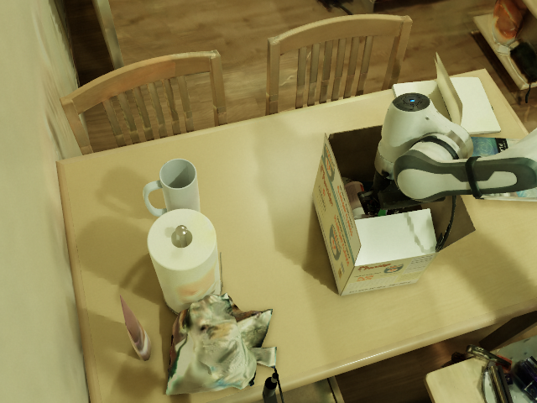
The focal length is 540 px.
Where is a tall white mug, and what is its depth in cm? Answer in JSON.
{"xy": [182, 182], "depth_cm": 129.6}
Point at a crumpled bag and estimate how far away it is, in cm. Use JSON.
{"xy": [230, 332], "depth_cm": 114.5}
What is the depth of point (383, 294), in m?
1.342
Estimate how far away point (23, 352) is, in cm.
82.8
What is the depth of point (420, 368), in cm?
201.9
